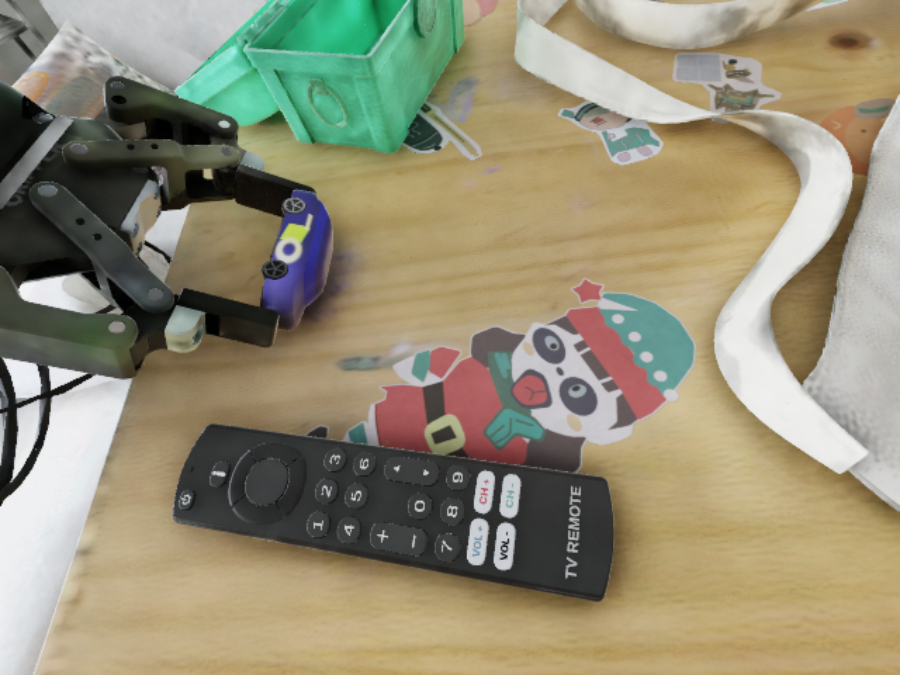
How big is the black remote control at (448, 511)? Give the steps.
Real size ≈ 15.3 cm
Edges: (185, 462), (614, 542)
Apparent size = √((614 − 185)² + (542 − 462)²) = 436 px
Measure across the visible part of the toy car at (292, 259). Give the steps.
Real size ≈ 2.7 cm
Edges: (271, 253), (327, 271)
Apparent size = √((327 − 271)² + (271 − 253)²) = 59 px
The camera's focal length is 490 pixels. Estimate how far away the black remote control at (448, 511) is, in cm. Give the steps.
Depth = focal length × real size / apparent size = 490 × 15.3 / 436 = 17.2 cm
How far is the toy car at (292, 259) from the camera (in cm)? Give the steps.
Depth = focal length × real size / apparent size = 490 × 2.7 / 59 = 22.4 cm
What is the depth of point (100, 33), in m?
1.267
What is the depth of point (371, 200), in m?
0.274
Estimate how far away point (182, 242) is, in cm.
27.6
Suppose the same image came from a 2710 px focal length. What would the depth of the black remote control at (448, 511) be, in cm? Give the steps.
Depth = focal length × real size / apparent size = 2710 × 15.3 / 436 = 95.1 cm
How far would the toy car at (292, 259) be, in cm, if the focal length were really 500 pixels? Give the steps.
Depth = focal length × real size / apparent size = 500 × 2.7 / 59 = 22.9 cm
